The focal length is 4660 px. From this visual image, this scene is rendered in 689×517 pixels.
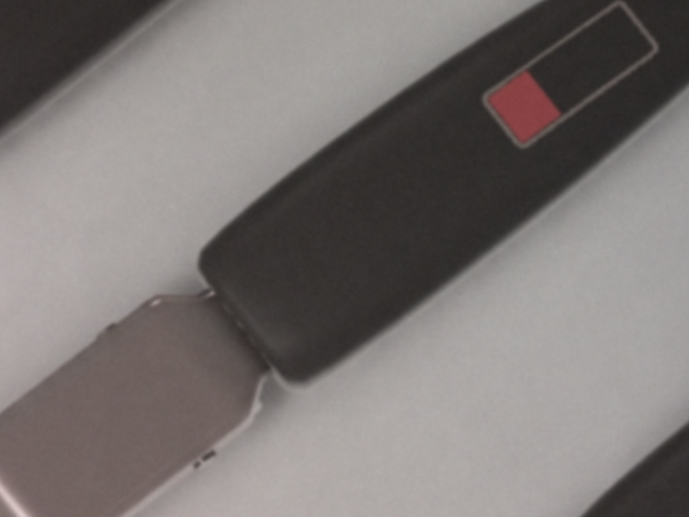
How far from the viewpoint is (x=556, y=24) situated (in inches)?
24.04

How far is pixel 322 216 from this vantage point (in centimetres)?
60.1

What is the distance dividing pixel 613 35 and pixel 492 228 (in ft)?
0.10

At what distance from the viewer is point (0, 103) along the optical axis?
0.60 metres

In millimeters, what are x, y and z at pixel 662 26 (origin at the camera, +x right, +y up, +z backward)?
(42, 31, -613)

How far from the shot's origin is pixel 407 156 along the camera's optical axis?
60.3 centimetres

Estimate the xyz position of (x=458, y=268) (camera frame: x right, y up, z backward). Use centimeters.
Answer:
(1.5, -0.1, -60.3)

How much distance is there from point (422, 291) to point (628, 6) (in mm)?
48

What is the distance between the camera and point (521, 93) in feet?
1.99

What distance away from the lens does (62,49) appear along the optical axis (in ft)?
1.99

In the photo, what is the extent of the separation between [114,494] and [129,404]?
0.039 feet

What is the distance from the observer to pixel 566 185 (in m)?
0.61

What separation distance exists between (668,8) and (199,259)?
0.232 feet

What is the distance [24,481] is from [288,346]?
3.8 centimetres

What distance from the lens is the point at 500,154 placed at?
604mm

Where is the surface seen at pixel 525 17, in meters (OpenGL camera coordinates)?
(0.024, 0.032, -0.611)

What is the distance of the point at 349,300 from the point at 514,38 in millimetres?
42

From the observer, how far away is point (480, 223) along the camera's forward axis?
0.60 metres
